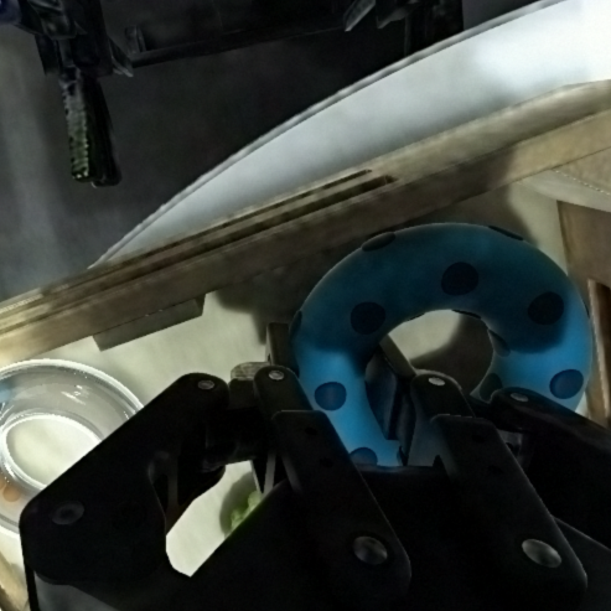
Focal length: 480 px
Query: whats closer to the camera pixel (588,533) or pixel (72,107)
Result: pixel (588,533)
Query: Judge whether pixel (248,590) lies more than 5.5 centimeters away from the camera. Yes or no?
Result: yes
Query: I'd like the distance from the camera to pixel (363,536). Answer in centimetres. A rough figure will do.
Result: 7
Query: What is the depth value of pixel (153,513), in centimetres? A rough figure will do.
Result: 8
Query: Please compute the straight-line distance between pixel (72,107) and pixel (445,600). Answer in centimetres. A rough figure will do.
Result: 31
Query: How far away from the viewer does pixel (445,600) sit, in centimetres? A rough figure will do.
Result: 7
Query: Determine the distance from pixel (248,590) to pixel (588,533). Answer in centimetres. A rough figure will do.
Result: 8
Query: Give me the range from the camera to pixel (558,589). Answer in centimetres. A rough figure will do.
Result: 7
